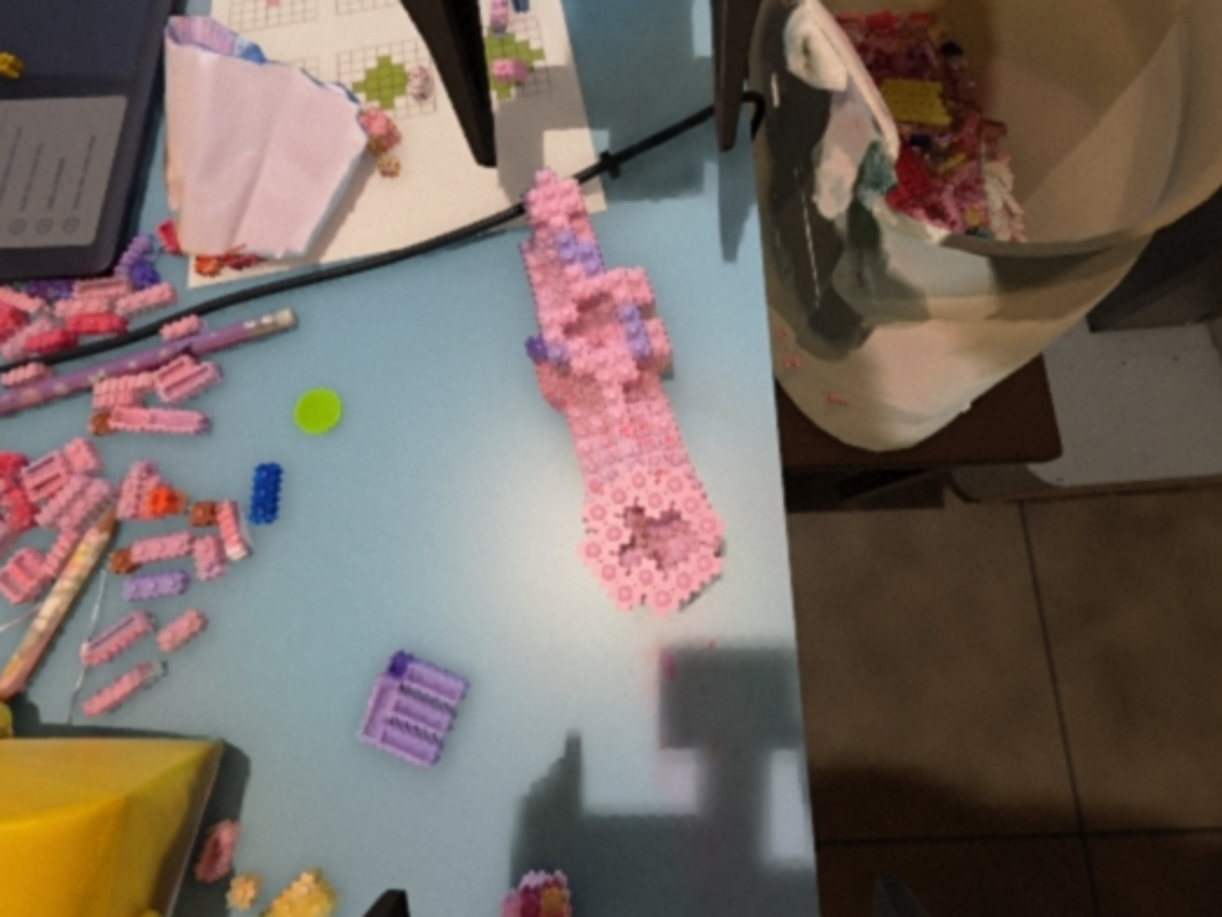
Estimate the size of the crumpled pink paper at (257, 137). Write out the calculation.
Physical size ~ 9.2 cm
Edges: (163, 136), (368, 140)
Size in the image = sqrt((368 - 163)**2 + (140 - 136)**2) = 205 px
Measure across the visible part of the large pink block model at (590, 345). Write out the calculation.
Physical size ~ 5.2 cm
Edges: (536, 364), (662, 320)
Size in the image = sqrt((662 - 536)**2 + (364 - 320)**2) = 133 px
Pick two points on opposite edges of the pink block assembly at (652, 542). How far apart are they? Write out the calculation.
Physical size ~ 3.7 cm
Edges: (608, 485), (689, 590)
Size in the image = sqrt((689 - 608)**2 + (590 - 485)**2) = 133 px
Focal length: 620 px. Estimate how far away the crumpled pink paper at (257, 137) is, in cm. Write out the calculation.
Depth = focal length * physical size / size in the image = 620 * 9.2 / 205 = 27.8 cm
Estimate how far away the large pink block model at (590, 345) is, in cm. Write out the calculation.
Depth = focal length * physical size / size in the image = 620 * 5.2 / 133 = 24.2 cm
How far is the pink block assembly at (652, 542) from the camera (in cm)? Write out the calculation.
Depth = focal length * physical size / size in the image = 620 * 3.7 / 133 = 17.2 cm
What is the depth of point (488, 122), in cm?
19.5
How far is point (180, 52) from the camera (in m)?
0.277
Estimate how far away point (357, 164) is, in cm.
28.9
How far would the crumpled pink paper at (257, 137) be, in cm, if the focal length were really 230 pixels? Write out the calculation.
Depth = focal length * physical size / size in the image = 230 * 9.2 / 205 = 10.3 cm
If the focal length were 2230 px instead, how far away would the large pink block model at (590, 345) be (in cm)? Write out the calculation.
Depth = focal length * physical size / size in the image = 2230 * 5.2 / 133 = 87.2 cm
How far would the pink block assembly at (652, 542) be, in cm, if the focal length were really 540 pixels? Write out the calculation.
Depth = focal length * physical size / size in the image = 540 * 3.7 / 133 = 15.0 cm
